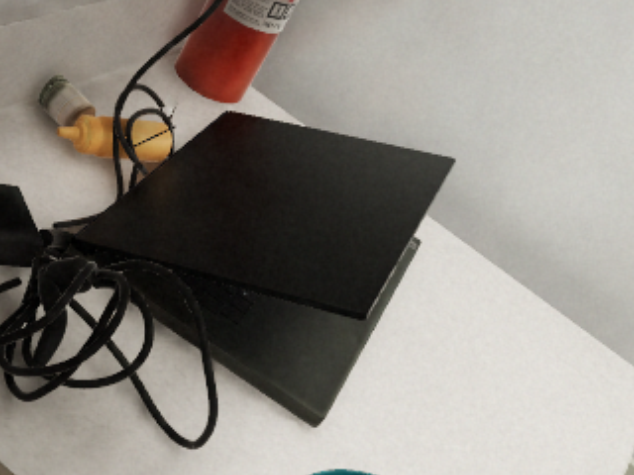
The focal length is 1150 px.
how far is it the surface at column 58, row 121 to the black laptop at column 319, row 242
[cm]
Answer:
27.5 cm.
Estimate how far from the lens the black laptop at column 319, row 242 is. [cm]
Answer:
92.9 cm.
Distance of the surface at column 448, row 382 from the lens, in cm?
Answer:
103.5 cm.
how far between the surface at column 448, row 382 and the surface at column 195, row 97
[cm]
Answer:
41.1 cm.
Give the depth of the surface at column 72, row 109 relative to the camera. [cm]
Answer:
101.4 cm.
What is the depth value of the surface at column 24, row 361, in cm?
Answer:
76.4 cm.
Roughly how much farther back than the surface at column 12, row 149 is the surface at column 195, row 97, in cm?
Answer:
25.3 cm.
